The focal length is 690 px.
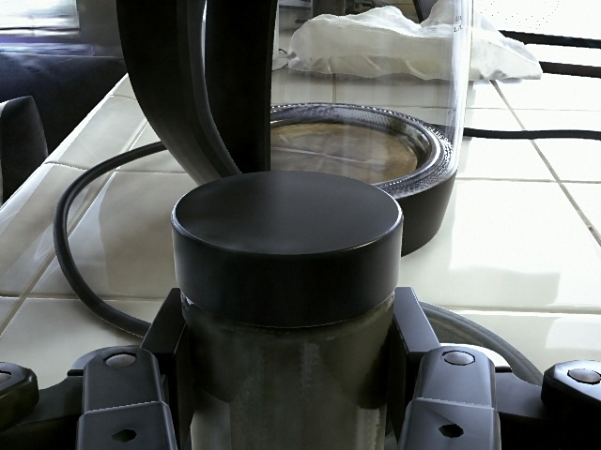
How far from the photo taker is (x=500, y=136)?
1.728 feet

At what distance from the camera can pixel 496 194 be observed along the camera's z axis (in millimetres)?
451

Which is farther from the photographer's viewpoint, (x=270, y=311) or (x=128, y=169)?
(x=128, y=169)

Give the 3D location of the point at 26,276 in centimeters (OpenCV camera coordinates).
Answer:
(-14.4, 2.7, 36.2)

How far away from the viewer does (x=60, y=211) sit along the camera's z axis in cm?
38.8

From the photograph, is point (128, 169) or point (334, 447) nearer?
point (334, 447)

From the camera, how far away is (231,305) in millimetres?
120

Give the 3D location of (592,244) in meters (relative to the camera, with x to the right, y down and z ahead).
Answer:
(0.168, 0.011, 0.395)

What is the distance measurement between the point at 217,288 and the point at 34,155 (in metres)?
0.860

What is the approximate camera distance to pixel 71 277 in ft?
1.122

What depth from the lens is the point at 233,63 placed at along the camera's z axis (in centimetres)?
31.9

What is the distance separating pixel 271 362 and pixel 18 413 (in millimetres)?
43

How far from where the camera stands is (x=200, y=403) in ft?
0.452

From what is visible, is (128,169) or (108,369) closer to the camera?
(108,369)

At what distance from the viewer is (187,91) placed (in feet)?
0.912

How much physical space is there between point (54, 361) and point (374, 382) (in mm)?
209

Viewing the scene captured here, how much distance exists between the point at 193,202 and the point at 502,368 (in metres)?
0.066
